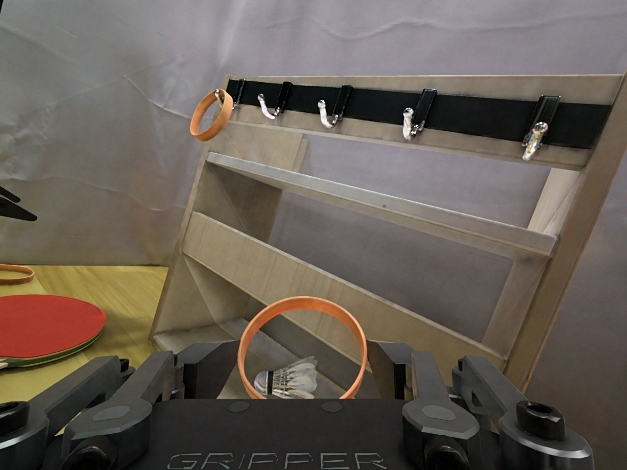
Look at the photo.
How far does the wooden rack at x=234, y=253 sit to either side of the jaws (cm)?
Around 8.9 cm to the left.
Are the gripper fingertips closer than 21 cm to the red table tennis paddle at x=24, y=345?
nope
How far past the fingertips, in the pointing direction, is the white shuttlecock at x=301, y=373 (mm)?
197 mm more.
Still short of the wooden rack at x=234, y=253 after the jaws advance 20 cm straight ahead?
nope
